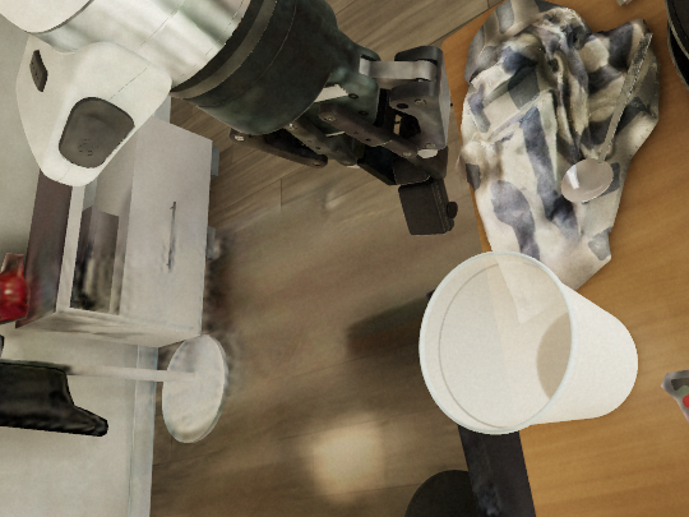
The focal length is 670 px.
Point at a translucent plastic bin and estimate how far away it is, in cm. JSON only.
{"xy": [526, 358], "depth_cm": 54.1}
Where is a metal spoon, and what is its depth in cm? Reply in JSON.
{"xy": [579, 178], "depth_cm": 54.1}
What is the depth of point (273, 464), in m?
2.09
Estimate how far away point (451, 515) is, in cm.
159.9
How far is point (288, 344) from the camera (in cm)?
217.5
